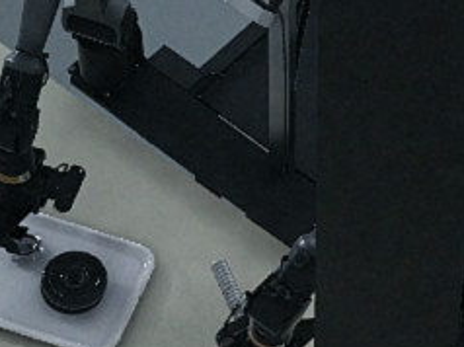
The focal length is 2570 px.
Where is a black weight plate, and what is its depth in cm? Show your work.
Position in the image: (92, 277)
Opposite edges: (40, 279), (106, 279)
Apparent size = 106 − 40 = 66 px
Physical size ≈ 9.3 cm
Distance from the camera = focal length × physical size ÷ apparent size = 2570 × 9.3 ÷ 66 = 362.1 cm
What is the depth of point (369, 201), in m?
1.80
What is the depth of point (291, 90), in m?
3.59
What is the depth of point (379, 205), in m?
1.80
